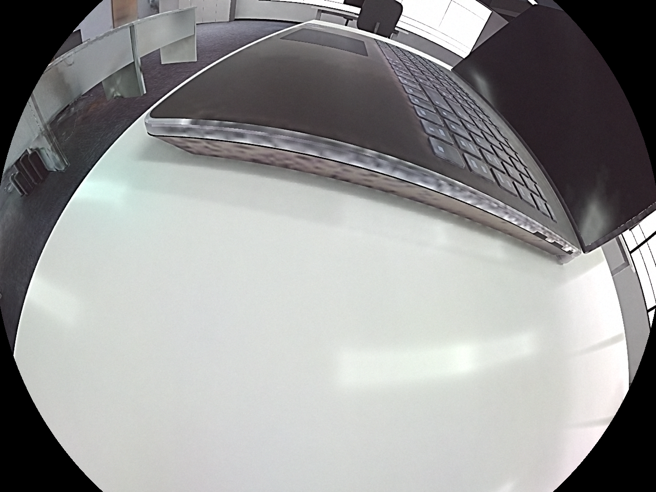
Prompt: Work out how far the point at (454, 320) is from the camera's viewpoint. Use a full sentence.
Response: The point at (454, 320) appears at a camera distance of 0.064 meters.

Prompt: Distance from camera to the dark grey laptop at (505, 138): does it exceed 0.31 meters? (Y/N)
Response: N

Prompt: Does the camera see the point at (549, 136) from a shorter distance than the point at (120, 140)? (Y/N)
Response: N

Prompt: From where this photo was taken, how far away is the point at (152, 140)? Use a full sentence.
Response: The z-distance from the camera to the point at (152, 140) is 0.074 meters.

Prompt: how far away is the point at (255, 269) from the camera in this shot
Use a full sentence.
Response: The scene depth at the point at (255, 269) is 0.059 meters.

